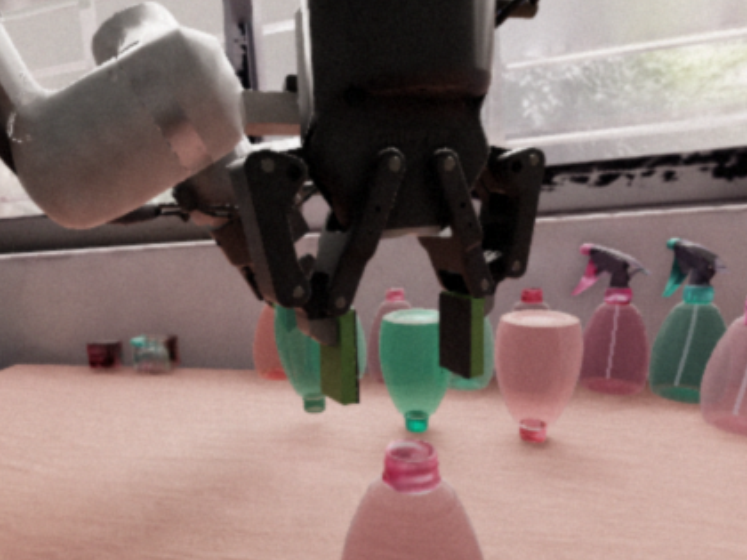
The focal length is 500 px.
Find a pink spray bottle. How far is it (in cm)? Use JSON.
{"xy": [610, 372], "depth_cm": 63.0}
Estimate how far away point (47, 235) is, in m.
1.059
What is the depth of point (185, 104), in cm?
34.7
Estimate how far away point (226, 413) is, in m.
0.657
